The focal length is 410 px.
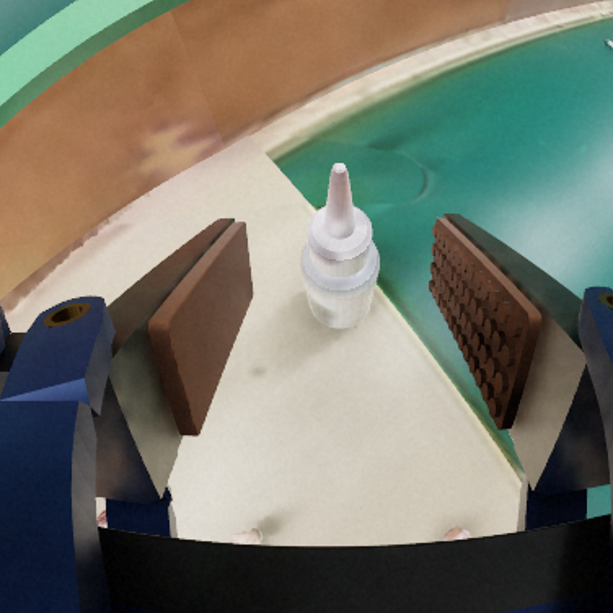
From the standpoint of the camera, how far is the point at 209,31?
12.5cm

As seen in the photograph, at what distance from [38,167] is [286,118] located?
0.119m

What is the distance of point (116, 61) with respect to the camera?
114 mm

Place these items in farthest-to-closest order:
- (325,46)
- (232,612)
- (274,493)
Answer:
(325,46) > (274,493) > (232,612)

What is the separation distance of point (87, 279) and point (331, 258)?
131mm

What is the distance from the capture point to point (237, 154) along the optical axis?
0.607ft

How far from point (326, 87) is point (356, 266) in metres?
0.132

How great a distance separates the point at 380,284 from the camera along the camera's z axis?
16.2 cm

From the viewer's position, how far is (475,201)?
17.0 centimetres

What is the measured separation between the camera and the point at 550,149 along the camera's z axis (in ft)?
0.582

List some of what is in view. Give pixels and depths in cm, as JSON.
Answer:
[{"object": "white glue bottle", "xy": [344, 299], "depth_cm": 11.9}]

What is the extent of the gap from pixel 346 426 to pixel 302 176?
0.363ft

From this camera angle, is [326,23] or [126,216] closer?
[326,23]

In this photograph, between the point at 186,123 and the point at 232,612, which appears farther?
the point at 186,123

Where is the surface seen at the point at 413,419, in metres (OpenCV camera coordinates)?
(0.040, 0.042, 0.144)

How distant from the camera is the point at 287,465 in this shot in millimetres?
143

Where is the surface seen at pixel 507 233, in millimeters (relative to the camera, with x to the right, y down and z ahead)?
(89, -34, 165)

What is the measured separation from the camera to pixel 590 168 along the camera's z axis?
0.567ft
